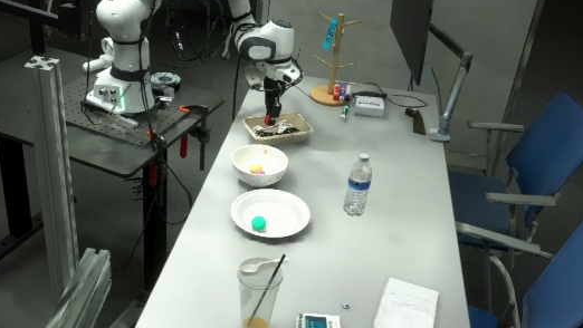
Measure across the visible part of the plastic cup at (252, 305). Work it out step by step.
True size ~ 7.4 cm
Edges: (240, 305), (274, 305)
Size in the image = 274 - 240 = 34 px
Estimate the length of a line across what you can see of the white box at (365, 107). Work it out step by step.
True size ~ 11.1 cm
Edges: (355, 107), (383, 107)
Size in the image = 383 - 355 = 28 px
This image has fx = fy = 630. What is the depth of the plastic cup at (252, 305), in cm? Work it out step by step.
Depth = focal length * true size / size in the image = 630 * 7.4 / 34 = 137.1 cm
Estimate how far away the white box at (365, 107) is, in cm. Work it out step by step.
Depth = focal length * true size / size in the image = 630 * 11.1 / 28 = 249.8 cm
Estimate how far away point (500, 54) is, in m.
3.106
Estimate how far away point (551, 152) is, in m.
2.384
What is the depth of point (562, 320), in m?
1.544
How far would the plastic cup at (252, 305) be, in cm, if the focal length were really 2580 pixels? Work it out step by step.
Depth = focal length * true size / size in the image = 2580 * 7.4 / 34 = 561.5 cm
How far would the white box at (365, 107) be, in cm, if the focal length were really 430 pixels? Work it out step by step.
Depth = focal length * true size / size in the image = 430 * 11.1 / 28 = 170.5 cm
